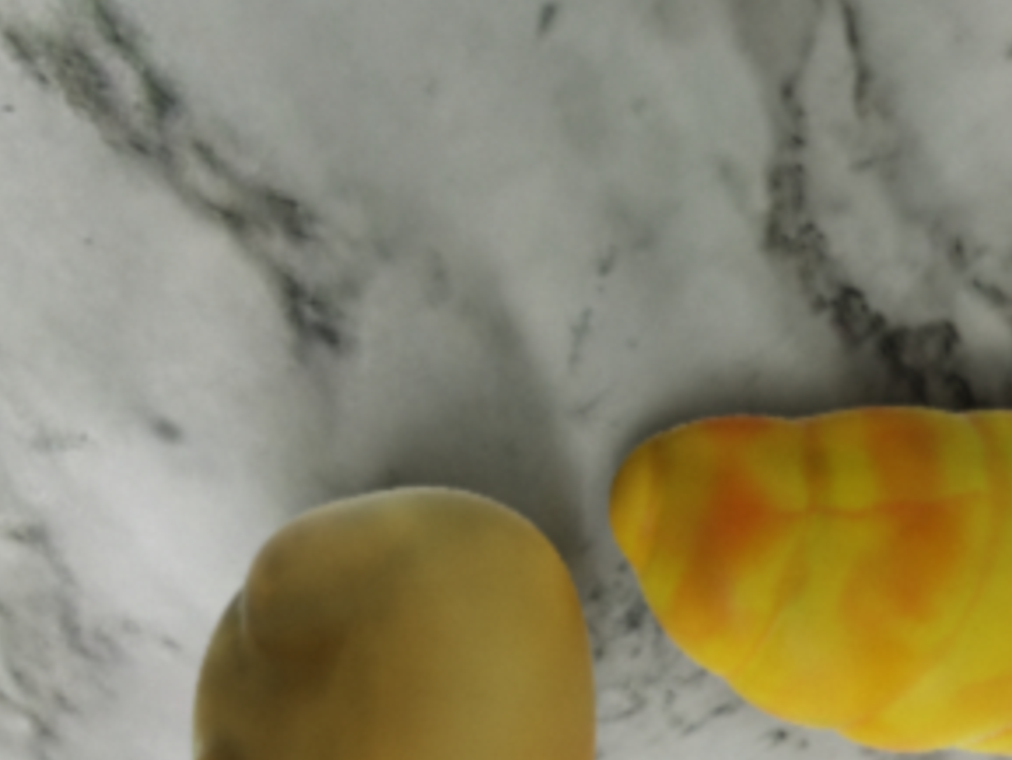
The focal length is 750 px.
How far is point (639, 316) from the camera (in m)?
0.135
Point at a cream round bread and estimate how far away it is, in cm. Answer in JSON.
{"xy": [379, 653], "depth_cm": 8.6}
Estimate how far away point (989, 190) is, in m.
0.132
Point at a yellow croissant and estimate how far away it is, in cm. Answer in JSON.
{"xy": [999, 642], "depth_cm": 11.9}
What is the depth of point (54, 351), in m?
0.133
